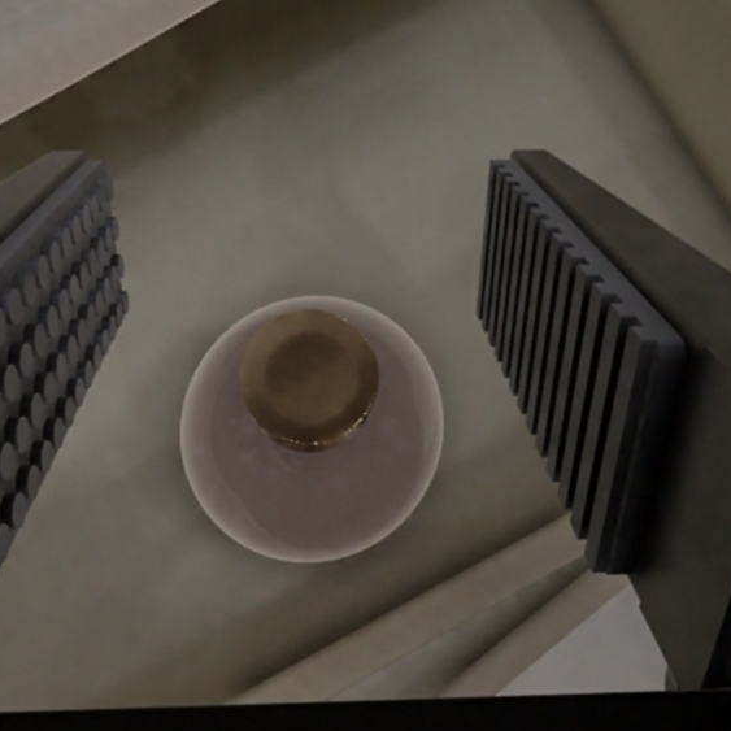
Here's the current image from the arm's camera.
[request] Quick one: depth of the point at (69,353)?
[a] 3 inches
[b] 2 inches
[reply] [a]
[request] Give me the depth of the point at (149,105).
[a] 6 inches
[b] 11 inches
[reply] [b]
[request] Which of these is closer to the viewer: the point at (369,75) or the point at (677,548)?
[a] the point at (369,75)
[b] the point at (677,548)
[reply] [b]
[request] the point at (268,518) or the point at (297,377) nearer to camera
[a] the point at (297,377)
[b] the point at (268,518)
[reply] [a]
[request] What depth does the camera see the point at (555,179) at?
[a] 9 inches
[b] 3 inches
[c] 6 inches
[d] 15 inches
[reply] [b]
